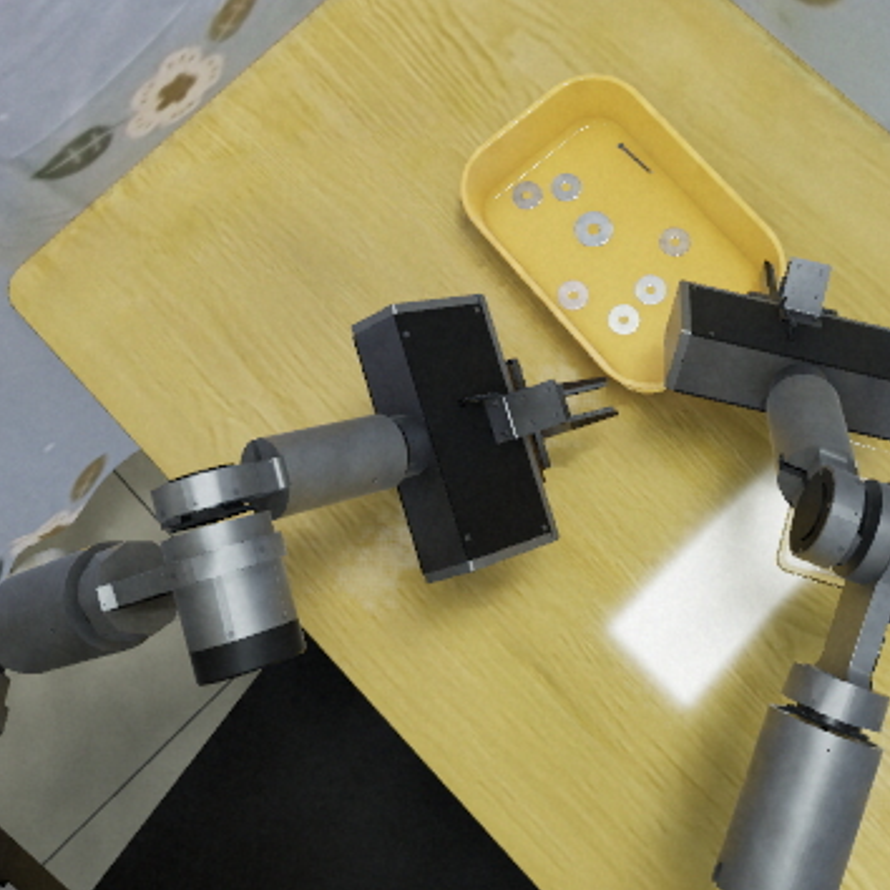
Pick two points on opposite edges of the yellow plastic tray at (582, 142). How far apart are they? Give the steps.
True span ≈ 16.4 cm
Opposite edges: (539, 296), (698, 154)
Span in pixels = √((698 - 539)² + (296 - 154)²) = 213 px
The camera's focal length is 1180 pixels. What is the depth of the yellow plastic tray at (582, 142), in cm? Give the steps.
Depth = focal length × true span / span in pixels = 1180 × 16.4 / 213 = 90.9 cm
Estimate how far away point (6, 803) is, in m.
1.564
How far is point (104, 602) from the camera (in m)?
0.605
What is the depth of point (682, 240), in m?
0.942
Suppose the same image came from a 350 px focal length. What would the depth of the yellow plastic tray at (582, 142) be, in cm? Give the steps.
Depth = focal length × true span / span in pixels = 350 × 16.4 / 213 = 26.9 cm
